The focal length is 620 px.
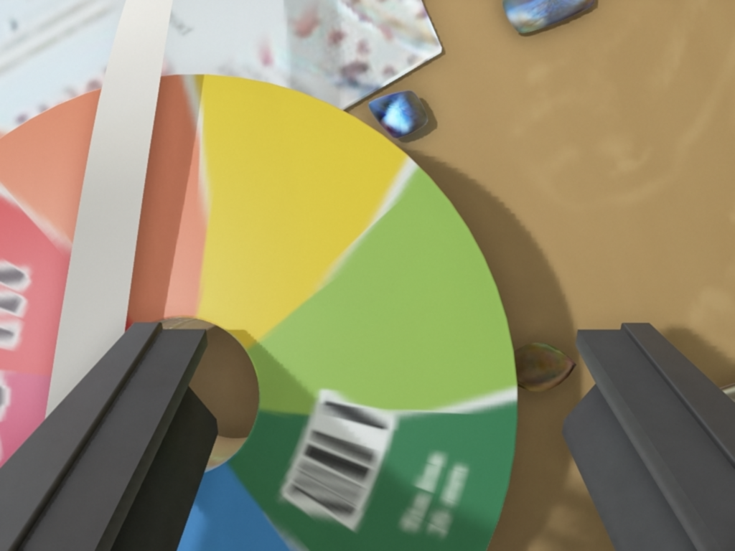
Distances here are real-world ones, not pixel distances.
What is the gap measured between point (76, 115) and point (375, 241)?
0.06 m

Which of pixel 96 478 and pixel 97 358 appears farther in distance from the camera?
pixel 97 358

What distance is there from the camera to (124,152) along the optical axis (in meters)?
0.11

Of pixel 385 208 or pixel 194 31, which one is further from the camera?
pixel 194 31

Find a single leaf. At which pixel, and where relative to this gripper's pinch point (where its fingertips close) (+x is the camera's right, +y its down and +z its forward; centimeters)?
(532, 369), offset (3.4, 0.6, 3.2)

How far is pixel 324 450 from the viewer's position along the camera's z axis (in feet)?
0.35

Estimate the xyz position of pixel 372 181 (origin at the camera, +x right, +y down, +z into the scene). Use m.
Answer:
(0.001, -0.017, 0.112)

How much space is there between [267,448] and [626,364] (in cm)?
6.1

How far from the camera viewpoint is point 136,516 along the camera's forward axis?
8.0 centimetres

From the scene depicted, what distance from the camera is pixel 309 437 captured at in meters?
0.11

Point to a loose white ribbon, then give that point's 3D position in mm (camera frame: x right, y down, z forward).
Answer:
(128,74), at (-42, -35, 108)

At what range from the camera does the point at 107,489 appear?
68 millimetres

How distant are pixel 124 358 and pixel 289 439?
0.03 metres

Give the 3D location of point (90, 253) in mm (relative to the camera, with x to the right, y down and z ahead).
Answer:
(-48, -4, 106)

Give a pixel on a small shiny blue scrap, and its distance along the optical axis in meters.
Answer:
[403,107], 0.148 meters

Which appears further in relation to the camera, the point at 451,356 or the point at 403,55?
the point at 403,55

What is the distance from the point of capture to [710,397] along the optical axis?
0.08 meters

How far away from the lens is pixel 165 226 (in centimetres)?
11.2

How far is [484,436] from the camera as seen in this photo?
0.11 m

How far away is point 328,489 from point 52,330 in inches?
2.25
